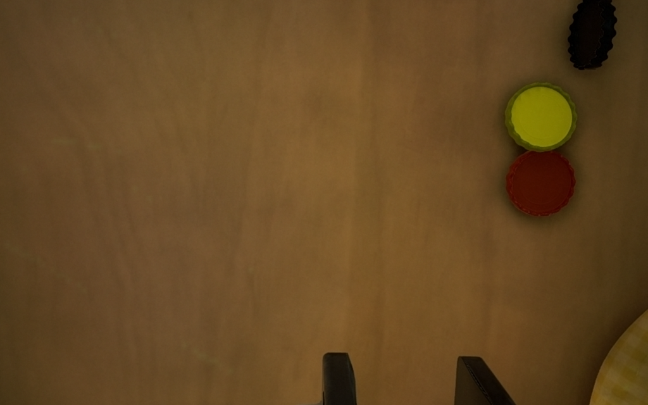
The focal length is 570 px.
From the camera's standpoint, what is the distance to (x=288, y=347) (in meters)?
0.28

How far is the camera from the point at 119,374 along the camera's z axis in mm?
276

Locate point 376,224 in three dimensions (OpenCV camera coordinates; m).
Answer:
(0.025, 0.010, 0.273)

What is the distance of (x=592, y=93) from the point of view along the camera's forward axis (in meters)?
0.27

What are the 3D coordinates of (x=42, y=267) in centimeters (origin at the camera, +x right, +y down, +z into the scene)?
(-13.2, 3.1, 26.9)

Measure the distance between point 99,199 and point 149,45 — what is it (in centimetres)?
7.4

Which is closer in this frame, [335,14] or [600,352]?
[335,14]

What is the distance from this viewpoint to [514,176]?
0.879 feet

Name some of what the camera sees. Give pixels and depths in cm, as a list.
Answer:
- black disc (598, 30): 24.2 cm
- red disc (553, 176): 26.9 cm
- yellow disc (548, 121): 26.2 cm

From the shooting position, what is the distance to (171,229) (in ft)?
0.88

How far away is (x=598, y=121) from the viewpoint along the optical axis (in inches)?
10.68

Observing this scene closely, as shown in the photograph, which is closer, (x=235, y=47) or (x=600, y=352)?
(x=235, y=47)

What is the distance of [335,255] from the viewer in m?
0.27

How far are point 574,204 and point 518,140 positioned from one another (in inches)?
1.80

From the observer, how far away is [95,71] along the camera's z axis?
0.26 metres

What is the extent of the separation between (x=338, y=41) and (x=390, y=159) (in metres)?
0.06

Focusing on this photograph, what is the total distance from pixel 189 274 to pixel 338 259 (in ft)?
0.23
